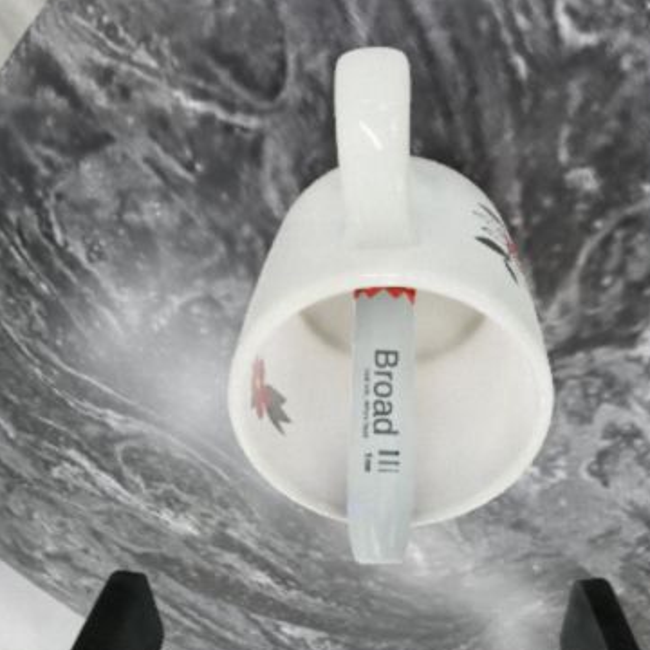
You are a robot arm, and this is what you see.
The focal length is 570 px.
### Estimate the real-world distance between the marker at <380, 338> and pixel <18, 121>.
a. 65 mm
b. 112 mm
c. 331 mm
d. 192 mm
d.

### Estimate the real-world distance between pixel <457, 529> and pixel <278, 35>.
a. 581 mm
b. 278 mm
b.

### Estimate the real-world distance between pixel <287, 46> and pixel <520, 569>.
a. 329 mm
b. 124 mm
c. 202 mm
d. 536 mm
a.

### Estimate the real-world distance between pixel <345, 432> and pixel <228, 255>.
a. 94 mm
b. 227 mm
c. 352 mm
d. 146 mm
a.

### For this image, determine the depth of pixel <457, 529>.
a. 83 mm
b. 162 mm
c. 318 mm
c.

### What distance separates the marker at <380, 338> from the camera?
a. 40 mm
b. 85 mm
c. 181 mm
c.

